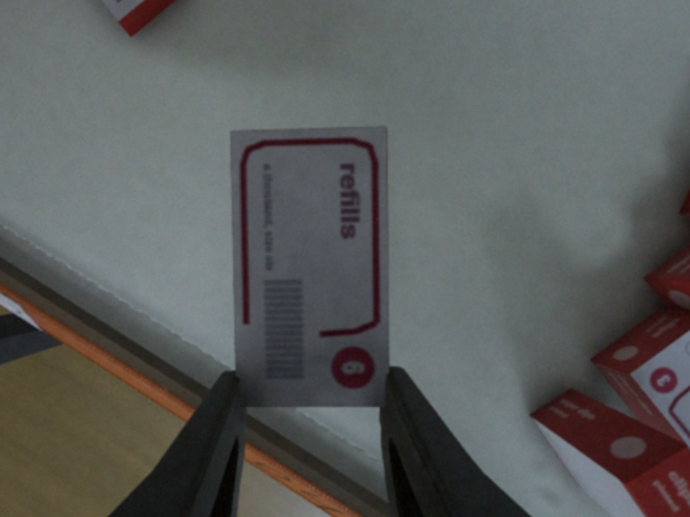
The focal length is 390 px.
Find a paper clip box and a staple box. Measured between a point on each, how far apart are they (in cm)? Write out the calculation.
Paper clip box: at (639, 471), depth: about 12.1 cm
Staple box: at (339, 329), depth: about 9.1 cm
Offset in the image plane: about 10.9 cm
Depth offset = 12.1 - 9.1 = 3.0 cm
Distance = sqrt(offset in the image plane^2 + depth offset^2) = sqrt(10.9^2 + 3.0^2) = 11.3 cm
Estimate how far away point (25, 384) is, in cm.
121.9
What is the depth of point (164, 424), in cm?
118.9
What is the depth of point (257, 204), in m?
0.091
